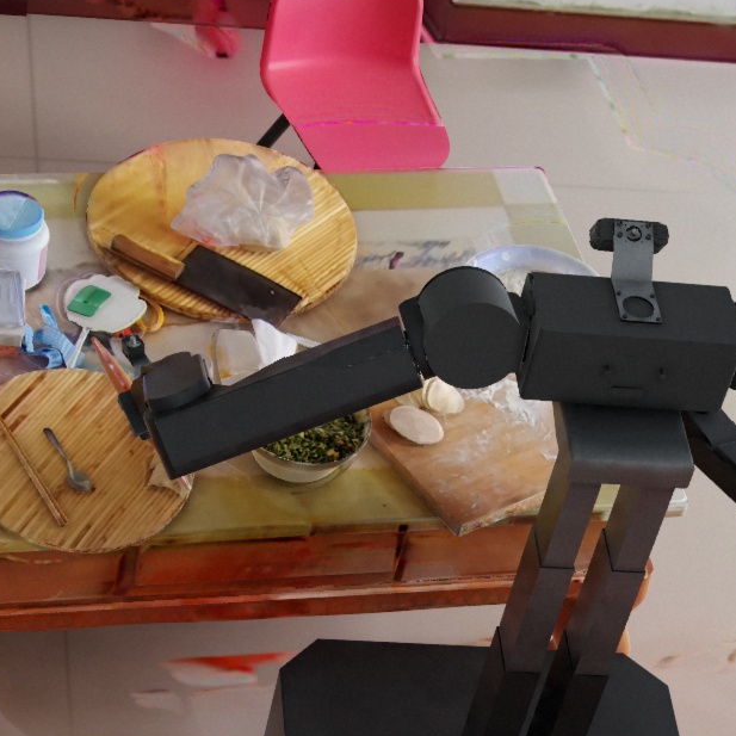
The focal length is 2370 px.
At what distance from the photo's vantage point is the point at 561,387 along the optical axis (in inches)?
114.75

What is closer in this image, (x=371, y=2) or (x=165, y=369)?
(x=165, y=369)

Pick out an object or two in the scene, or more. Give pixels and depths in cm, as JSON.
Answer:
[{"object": "round bamboo board", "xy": [18, 509], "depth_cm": 333.4}, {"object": "dough wrapper", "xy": [444, 404], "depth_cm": 361.1}, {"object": "small green slab", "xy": [94, 295], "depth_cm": 368.6}, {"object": "white hand fan", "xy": [118, 313], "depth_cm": 367.2}, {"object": "dark cleaver", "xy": [226, 288], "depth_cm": 373.4}]

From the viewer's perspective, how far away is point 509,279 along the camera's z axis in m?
3.800

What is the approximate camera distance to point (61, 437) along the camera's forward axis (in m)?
3.442

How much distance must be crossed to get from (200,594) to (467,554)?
0.410 meters

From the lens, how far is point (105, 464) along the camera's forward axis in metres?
3.421

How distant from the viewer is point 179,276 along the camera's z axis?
373.1 centimetres

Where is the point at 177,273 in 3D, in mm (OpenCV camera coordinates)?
(-299, -148, 3720)

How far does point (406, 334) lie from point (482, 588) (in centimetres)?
86.8

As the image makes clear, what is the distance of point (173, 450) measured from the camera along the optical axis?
2895 millimetres

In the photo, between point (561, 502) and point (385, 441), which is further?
point (385, 441)

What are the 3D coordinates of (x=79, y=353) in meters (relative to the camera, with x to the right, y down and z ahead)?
(-0.438, -0.022, 3.596)

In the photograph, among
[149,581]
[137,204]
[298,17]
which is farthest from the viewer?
[298,17]

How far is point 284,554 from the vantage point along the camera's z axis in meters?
3.486

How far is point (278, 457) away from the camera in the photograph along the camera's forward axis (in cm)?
339.6

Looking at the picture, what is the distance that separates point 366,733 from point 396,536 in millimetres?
292

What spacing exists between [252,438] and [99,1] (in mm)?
2435
